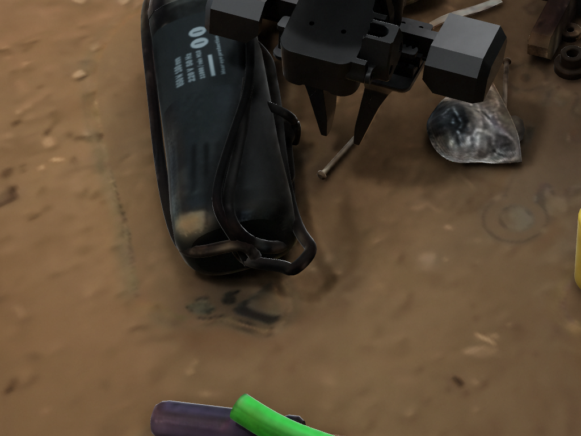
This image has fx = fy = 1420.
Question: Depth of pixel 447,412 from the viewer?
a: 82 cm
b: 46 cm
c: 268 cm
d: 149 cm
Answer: a: 82 cm

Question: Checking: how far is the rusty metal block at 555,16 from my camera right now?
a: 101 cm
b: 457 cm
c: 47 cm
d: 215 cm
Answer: a: 101 cm

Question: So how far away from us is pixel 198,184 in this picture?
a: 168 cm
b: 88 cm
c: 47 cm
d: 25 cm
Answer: b: 88 cm

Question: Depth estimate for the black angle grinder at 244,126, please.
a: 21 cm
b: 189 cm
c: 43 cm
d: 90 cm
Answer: d: 90 cm

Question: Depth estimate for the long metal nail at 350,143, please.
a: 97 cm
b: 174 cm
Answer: a: 97 cm

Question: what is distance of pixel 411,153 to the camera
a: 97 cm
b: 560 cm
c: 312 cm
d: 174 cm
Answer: a: 97 cm

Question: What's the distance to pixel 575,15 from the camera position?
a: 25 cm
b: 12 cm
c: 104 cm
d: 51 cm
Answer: c: 104 cm

